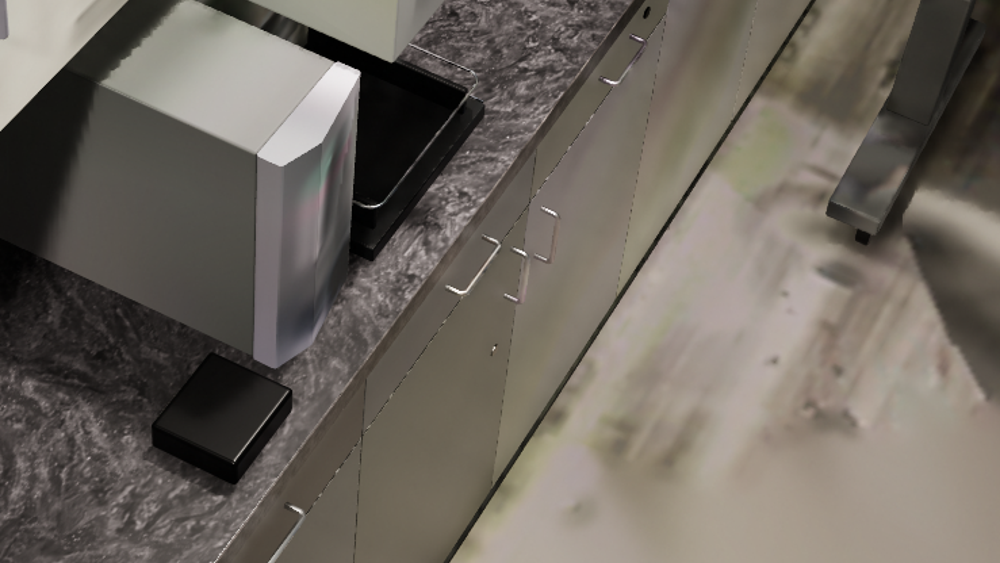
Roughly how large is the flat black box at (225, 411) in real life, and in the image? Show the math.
Real span ≈ 12.4 cm
Endpoints: (187, 462), (256, 372)
Span in the image = √((256 - 187)² + (462 - 372)²) = 113 px
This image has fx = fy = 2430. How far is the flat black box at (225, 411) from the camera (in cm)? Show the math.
Depth = focal length × real span / span in the image = 2430 × 12.4 / 113 = 266.7 cm
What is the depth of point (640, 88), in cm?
348.1
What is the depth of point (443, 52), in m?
3.082
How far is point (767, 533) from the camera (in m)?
3.652
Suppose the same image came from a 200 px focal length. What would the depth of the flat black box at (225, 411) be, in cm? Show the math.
Depth = focal length × real span / span in the image = 200 × 12.4 / 113 = 21.9 cm
